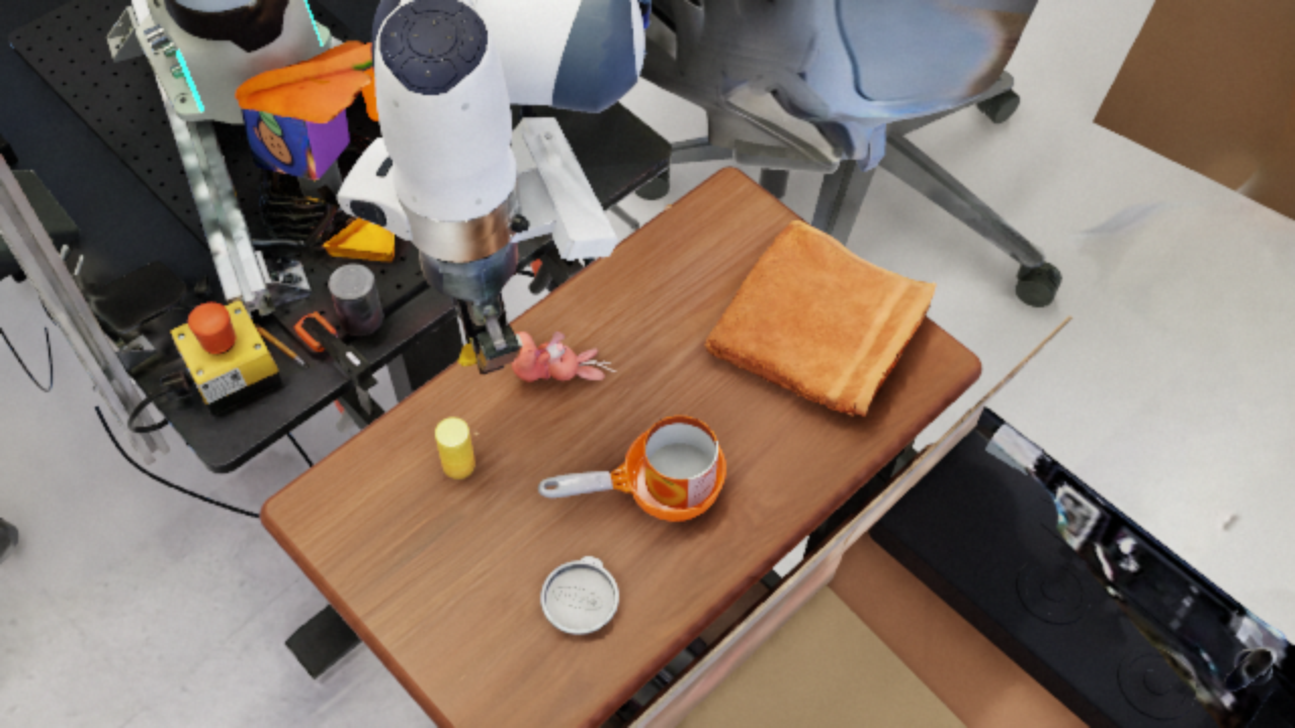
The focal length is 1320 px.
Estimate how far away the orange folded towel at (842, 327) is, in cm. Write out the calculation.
True size: about 16.9 cm
Opposite edges: (742, 281), (900, 354)
Apparent size = sqrt((900 - 742)^2 + (354 - 281)^2) = 174 px
Depth = focal length * true size / apparent size = 1320 * 16.9 / 174 = 128.2 cm
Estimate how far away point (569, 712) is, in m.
1.068
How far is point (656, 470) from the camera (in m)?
1.173
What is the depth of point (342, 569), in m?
1.132
